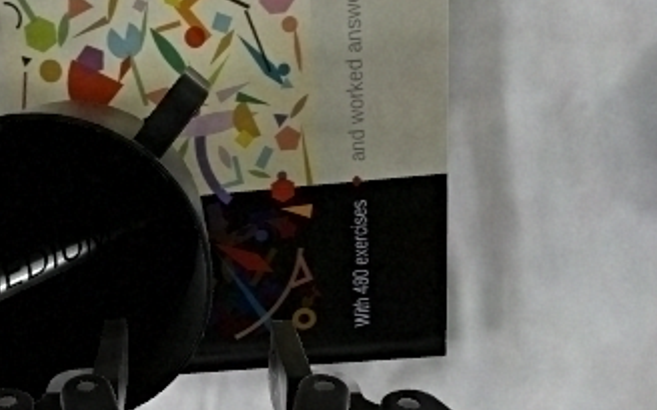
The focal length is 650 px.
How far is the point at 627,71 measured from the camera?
369mm

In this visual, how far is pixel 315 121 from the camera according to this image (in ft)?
1.044

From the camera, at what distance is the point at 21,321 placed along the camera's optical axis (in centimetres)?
29.4

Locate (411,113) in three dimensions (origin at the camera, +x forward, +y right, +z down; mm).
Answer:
(326, 35, -43)

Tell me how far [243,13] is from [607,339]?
27.6 cm

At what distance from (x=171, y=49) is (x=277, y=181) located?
0.082 meters

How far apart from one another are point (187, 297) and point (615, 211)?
0.237 meters

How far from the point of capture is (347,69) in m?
0.315

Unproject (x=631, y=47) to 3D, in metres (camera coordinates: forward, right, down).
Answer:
(0.365, 0.141, -0.077)

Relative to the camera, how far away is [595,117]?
0.373 meters

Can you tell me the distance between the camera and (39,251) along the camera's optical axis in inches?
9.79

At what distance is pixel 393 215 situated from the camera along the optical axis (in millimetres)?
339

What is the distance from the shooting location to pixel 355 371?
392 millimetres

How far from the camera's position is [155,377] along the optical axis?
0.255 m

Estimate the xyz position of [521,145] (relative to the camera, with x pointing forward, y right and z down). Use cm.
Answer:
(36.7, 9.3, -3.1)
